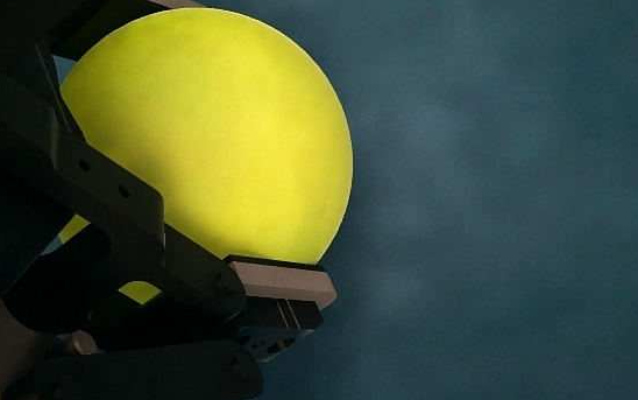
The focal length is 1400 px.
In this image, which is closer: the point at (436,57) or the point at (321,215)?
A. the point at (321,215) B. the point at (436,57)
Answer: A
Estimate depth: the point at (552,289).
A. 32.0 cm B. 16.7 cm
Answer: A
Of the two, the point at (267,320) and the point at (385,300), which is closest to the camera?
A. the point at (385,300) B. the point at (267,320)
Answer: B
How far does the point at (226,8) lie from the point of view of this shot?
A. 10.9 cm B. 5.8 cm C. 38.0 cm D. 20.3 cm
Answer: C
the camera and the point at (531,160) more than 60 cm apart?
A. Yes B. No
Answer: B
Now find how far the point at (226,8) is from the point at (531,160).
A. 10.1 cm B. 4.8 cm C. 2.2 cm D. 1.0 cm
Answer: A
